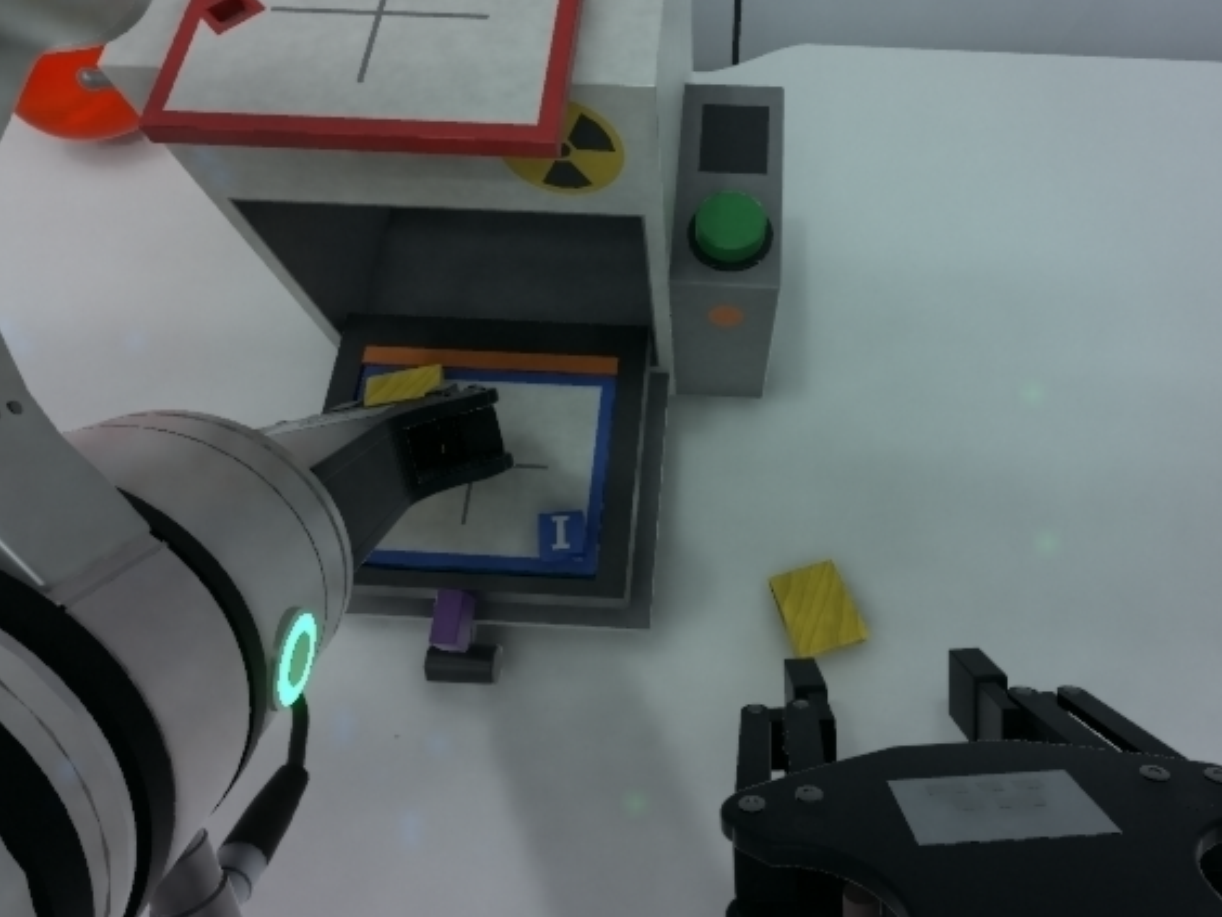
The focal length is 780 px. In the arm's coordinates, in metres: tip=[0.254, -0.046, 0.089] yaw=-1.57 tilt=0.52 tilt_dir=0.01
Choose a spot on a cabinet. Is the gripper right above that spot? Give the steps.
Cabinet: at (408, 269)
Going straight down, the gripper lands at: (821, 718)
Error right in the picture: about -0.168 m
Error up in the picture: about 0.199 m
Picture right, in the arm's axes = (cos(yaw), sin(yaw)) = (cos(-1.57), sin(-1.57)) = (0.001, -1.000)
Picture up, in the arm's axes = (-sin(yaw), cos(yaw)) = (1.000, 0.001)
Move = error right * picture right + error up * picture up = -0.168 * (0.001, -1.000) + 0.199 * (1.000, 0.001) = (0.199, 0.168) m
Target = tip + move = (0.254, -0.046) + (0.199, 0.168) = (0.453, 0.122) m
Distance to move = sqrt(0.199^2 + 0.168^2) = 0.260 m
Lined up (within 0.02 m)? 0.260 >= 0.02, so no
